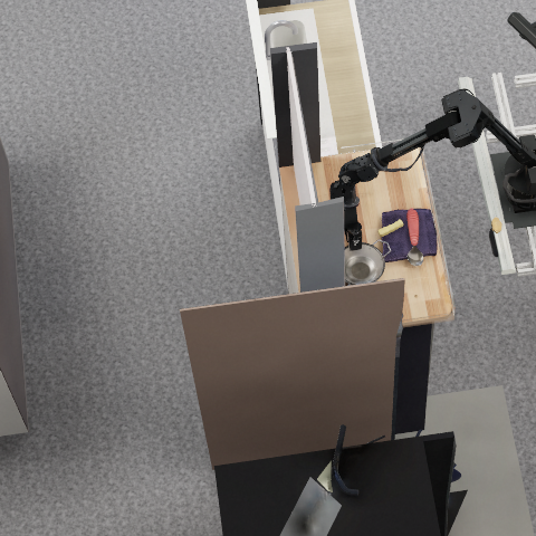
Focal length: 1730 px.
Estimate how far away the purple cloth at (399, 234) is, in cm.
358.8
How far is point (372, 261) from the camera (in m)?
3.44
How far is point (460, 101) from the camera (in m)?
3.20
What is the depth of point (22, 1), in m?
4.46
